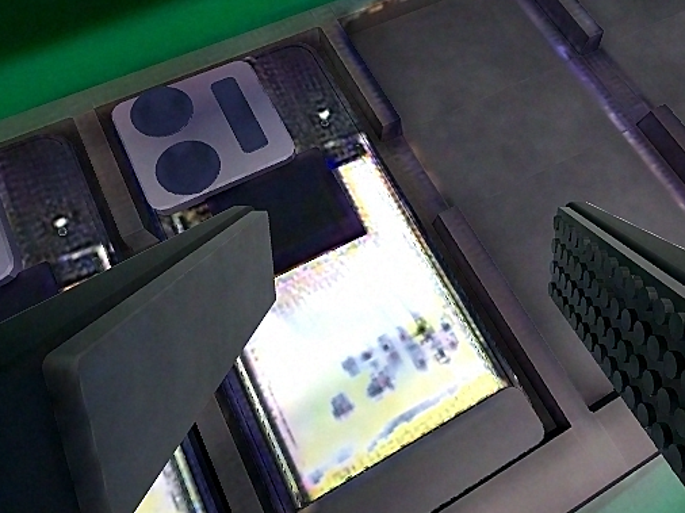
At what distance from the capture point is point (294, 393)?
14.7 cm

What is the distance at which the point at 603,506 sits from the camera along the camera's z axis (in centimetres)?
14.9

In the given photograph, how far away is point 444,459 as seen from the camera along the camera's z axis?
137 millimetres

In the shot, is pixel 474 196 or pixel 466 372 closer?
pixel 466 372

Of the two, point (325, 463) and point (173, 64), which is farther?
point (173, 64)

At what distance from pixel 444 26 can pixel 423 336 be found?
0.133m

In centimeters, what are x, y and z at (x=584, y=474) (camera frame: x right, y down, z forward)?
(6.8, 6.1, 13.2)

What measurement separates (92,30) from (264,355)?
0.583 ft

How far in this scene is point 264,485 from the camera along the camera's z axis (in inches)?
5.47

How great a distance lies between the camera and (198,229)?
0.291ft

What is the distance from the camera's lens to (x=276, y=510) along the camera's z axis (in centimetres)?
13.6

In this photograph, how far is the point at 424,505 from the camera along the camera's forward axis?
133mm

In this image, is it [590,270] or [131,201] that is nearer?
[590,270]

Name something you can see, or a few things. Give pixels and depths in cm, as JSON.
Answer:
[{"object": "phone", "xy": [344, 383], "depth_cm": 14.7}]

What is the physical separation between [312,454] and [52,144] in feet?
0.442

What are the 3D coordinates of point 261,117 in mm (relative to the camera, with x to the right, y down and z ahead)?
(-27, -48, 177)

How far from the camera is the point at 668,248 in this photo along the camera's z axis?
6.5 centimetres

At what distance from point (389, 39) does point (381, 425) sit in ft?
0.491
